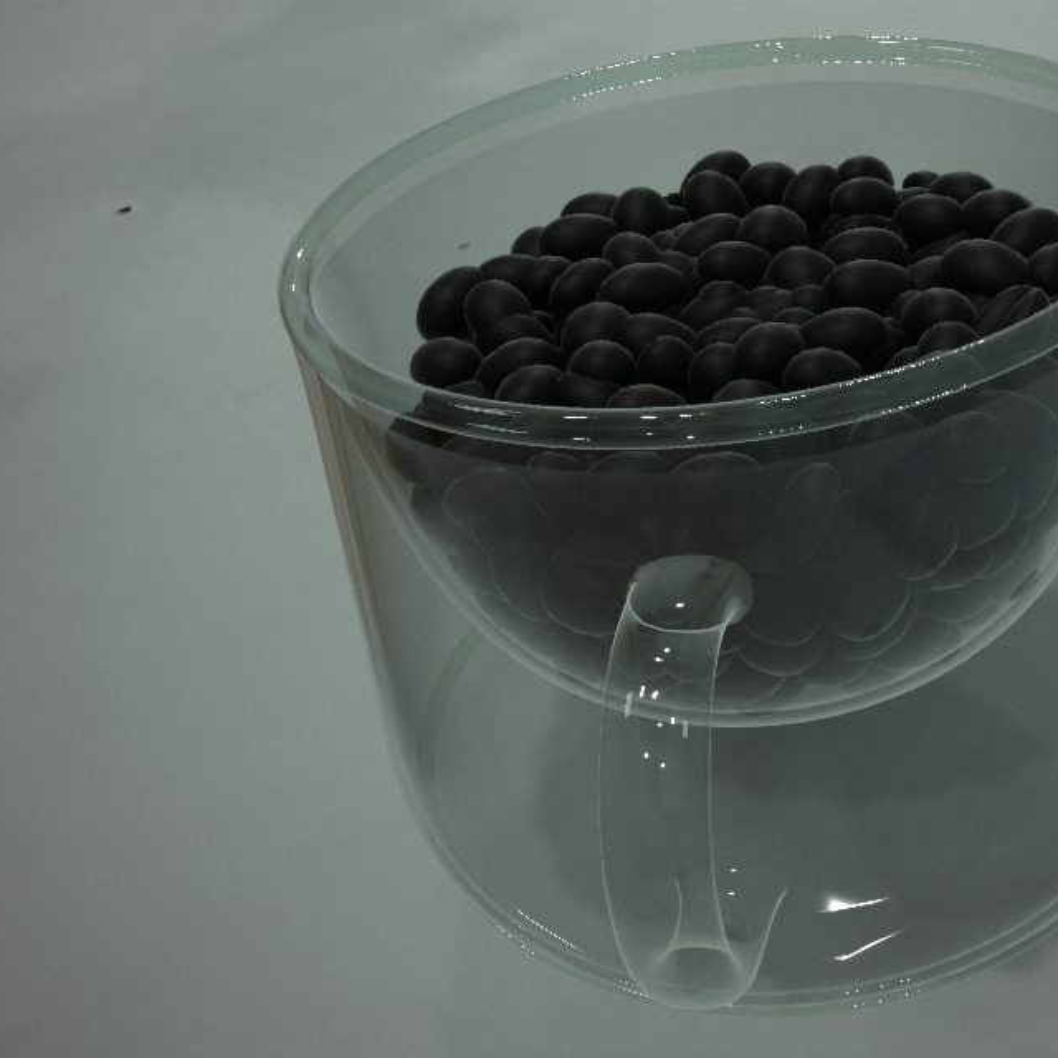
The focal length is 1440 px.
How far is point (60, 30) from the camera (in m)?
0.528
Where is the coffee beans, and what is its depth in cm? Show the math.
Location: (832, 190)
Opposite edges: (782, 202), (894, 183)
Size in the image = sqrt((894 - 782)^2 + (202 - 183)^2) = 114 px
Physical size ≈ 1.4 cm
Distance from the camera = focal length * physical size / size in the image = 1440 * 1.4 / 114 = 17.7 cm
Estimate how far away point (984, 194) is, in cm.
15.9
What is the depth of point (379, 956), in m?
0.164
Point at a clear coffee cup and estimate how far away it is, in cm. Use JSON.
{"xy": [867, 645], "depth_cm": 12.2}
